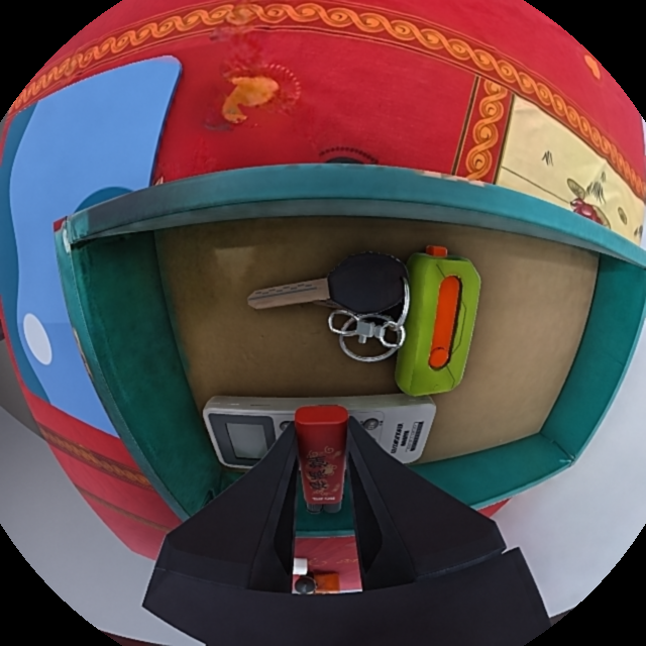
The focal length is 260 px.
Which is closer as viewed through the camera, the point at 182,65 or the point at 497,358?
the point at 182,65

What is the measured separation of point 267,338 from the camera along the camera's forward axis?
0.429 feet

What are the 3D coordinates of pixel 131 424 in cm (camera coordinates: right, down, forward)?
(-8.7, 4.6, 9.1)

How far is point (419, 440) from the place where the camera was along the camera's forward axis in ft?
0.469

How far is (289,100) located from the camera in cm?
9.0

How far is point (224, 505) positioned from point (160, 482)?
0.327 feet

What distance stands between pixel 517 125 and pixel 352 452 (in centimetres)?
18.9

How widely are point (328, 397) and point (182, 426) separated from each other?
0.089 m

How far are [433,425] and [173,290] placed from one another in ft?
0.593

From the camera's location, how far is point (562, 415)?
0.155 m

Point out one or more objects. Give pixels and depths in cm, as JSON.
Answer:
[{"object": "red lighter", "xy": [329, 468], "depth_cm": 10.3}]

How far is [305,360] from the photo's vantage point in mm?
136

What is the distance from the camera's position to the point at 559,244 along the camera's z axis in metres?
0.115

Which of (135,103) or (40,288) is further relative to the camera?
(40,288)

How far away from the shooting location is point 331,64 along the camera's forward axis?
82 mm

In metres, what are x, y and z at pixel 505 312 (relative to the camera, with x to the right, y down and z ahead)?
(0.109, -0.006, 0.131)

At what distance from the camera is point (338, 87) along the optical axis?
0.088 metres
